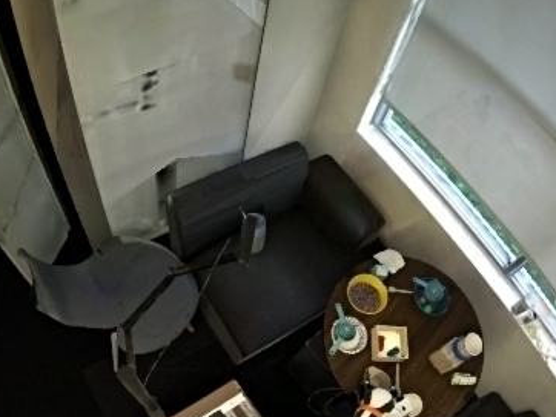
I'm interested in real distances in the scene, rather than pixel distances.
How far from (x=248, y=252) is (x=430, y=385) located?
962 mm

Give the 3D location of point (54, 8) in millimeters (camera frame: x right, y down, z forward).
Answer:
(-793, -731, 1229)

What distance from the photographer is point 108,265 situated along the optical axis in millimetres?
2198

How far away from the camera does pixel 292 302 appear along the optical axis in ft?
7.610

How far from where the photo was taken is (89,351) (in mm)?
2314

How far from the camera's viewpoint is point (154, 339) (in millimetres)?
2021

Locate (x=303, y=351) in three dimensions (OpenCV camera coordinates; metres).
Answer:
(0.138, 0.745, 2.077)

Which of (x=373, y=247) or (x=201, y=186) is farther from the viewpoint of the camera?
(x=373, y=247)

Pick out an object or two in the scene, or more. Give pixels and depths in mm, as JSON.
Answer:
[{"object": "wooden box", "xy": [389, 333], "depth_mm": 1613}]

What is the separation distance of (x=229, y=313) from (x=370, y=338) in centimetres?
89.3

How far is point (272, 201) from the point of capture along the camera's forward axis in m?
2.563

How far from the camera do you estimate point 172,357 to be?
2408mm

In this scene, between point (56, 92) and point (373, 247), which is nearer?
point (56, 92)

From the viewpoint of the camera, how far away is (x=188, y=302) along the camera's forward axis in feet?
7.192

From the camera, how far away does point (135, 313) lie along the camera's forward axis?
3.947 feet

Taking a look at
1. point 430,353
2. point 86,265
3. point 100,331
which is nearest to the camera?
point 430,353

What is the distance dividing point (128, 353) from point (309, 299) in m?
1.353

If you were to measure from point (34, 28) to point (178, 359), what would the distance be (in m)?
2.007
